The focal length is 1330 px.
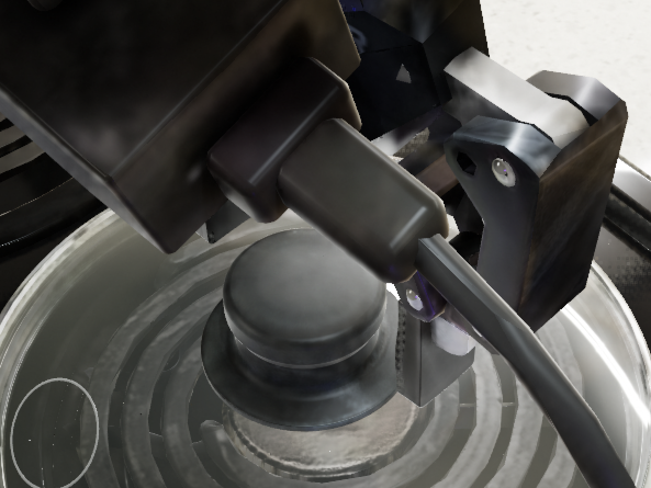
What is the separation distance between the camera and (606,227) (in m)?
0.44

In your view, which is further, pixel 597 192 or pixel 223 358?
pixel 223 358

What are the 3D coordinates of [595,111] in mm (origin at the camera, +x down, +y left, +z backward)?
(-24, -50, -246)

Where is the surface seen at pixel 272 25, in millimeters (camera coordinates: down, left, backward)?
(-25, 6, -151)

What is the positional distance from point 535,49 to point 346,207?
447mm

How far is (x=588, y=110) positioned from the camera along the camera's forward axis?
9.70 inches

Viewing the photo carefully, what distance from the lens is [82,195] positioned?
1.476ft

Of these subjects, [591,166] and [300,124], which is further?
[591,166]

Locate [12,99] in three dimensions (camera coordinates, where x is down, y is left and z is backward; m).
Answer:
(-0.017, 0.036, -0.154)

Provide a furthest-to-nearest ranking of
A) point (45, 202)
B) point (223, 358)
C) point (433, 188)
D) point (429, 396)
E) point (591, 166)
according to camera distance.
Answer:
point (45, 202)
point (223, 358)
point (429, 396)
point (433, 188)
point (591, 166)

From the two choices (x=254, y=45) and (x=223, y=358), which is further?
(x=223, y=358)

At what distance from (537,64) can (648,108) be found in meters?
0.05

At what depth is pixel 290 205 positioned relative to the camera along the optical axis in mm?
153

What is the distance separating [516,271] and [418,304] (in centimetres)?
3.9

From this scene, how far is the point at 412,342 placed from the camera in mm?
310

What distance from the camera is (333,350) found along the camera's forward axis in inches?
12.89

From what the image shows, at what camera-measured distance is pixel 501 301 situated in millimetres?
148

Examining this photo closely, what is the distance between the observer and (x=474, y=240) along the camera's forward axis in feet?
0.97

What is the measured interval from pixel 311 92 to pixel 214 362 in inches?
8.05

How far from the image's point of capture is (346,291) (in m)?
0.33

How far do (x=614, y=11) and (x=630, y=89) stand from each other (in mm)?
53

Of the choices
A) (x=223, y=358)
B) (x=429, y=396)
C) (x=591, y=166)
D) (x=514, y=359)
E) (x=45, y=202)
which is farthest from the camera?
(x=45, y=202)

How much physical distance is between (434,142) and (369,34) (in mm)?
45
